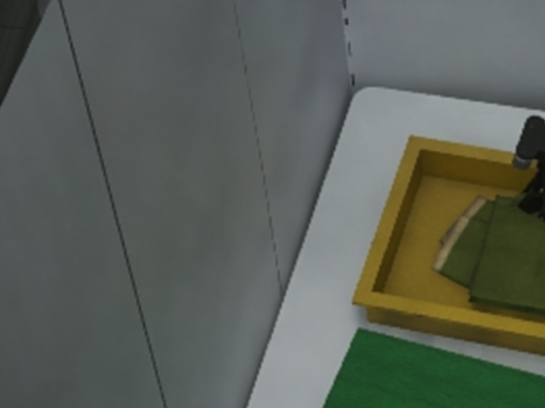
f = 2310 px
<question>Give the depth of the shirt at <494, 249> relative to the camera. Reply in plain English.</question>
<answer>Maybe 3.23 m.</answer>
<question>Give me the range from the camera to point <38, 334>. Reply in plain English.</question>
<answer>It's 2.33 m away.</answer>
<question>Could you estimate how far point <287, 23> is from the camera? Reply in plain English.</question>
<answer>Close to 3.08 m.</answer>
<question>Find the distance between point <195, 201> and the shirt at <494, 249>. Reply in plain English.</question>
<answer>It comes to 0.61 m.</answer>
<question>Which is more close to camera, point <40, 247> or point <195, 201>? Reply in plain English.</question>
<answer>Point <40, 247>.</answer>
